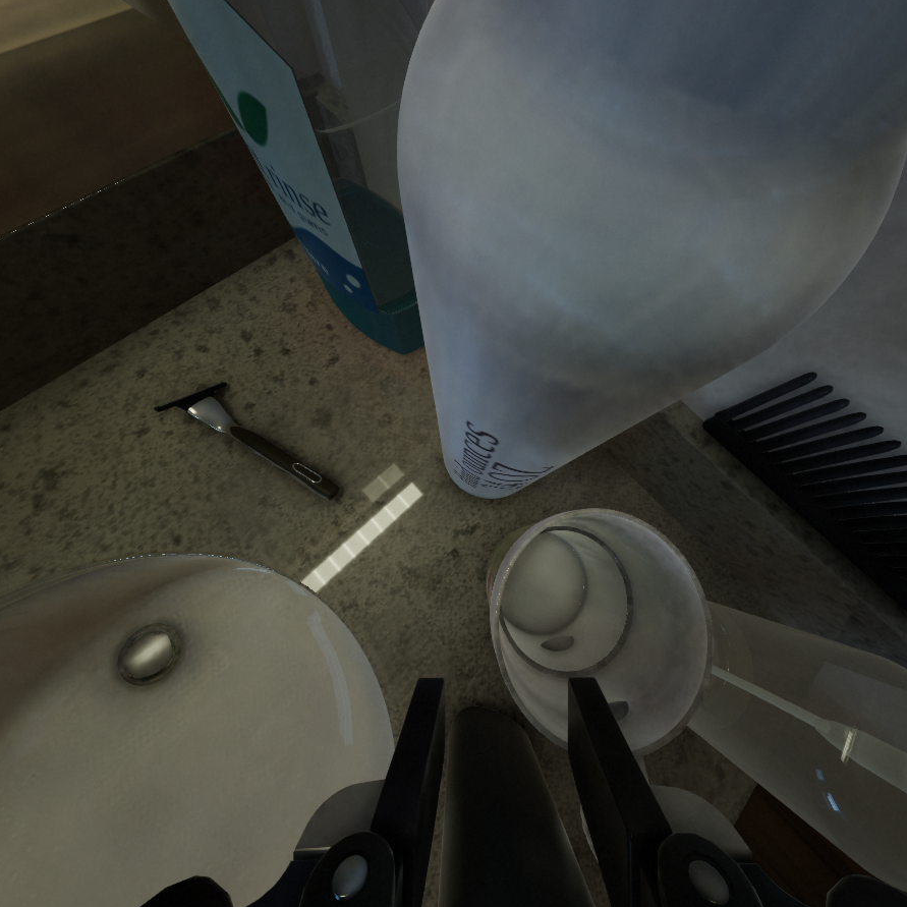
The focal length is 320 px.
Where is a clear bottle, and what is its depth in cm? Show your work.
Pixel: (829, 747)
Edges: (791, 810), (906, 668)
Size in pixels = sqrt((906 - 791)^2 + (810 - 668)^2) = 183 px
True size ≈ 7.1 cm
Distance from the camera = focal length * true size / size in pixels = 320 * 7.1 / 183 = 12.4 cm
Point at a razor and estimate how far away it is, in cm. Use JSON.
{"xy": [256, 443], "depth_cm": 22.5}
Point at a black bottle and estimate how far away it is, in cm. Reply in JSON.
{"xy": [496, 858], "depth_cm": 11.0}
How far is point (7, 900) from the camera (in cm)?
25.5
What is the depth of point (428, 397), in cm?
26.1
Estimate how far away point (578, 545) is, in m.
0.222
